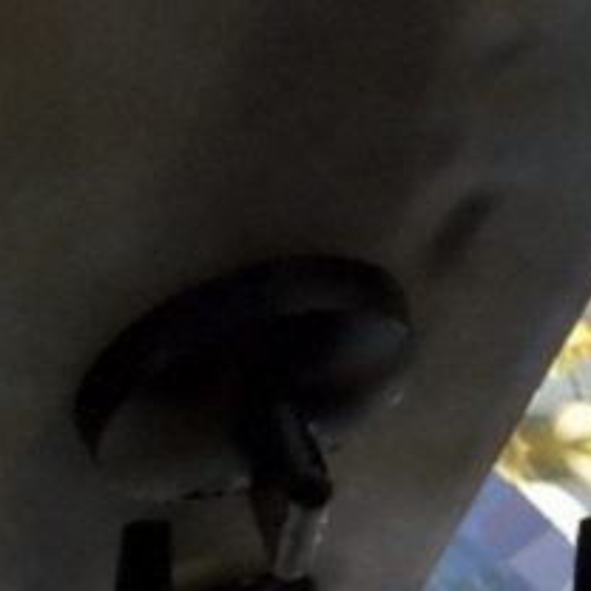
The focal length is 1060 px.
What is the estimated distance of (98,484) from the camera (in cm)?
21.1

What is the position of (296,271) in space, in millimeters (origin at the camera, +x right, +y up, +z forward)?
(0, 4, 174)

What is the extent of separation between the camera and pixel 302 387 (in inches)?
7.09

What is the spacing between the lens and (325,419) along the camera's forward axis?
0.192m

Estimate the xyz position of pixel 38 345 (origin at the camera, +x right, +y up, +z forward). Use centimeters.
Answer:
(-4.1, -0.8, 16.7)

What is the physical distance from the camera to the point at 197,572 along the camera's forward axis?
0.885 ft

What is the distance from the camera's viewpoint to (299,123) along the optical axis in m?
0.150

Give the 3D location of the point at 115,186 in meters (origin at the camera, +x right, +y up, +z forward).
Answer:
(-0.025, 0.015, 0.146)

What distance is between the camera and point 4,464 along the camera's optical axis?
0.629ft

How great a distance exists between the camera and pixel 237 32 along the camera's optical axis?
13.3cm

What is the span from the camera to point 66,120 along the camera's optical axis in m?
0.133

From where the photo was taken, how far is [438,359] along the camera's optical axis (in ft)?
0.732
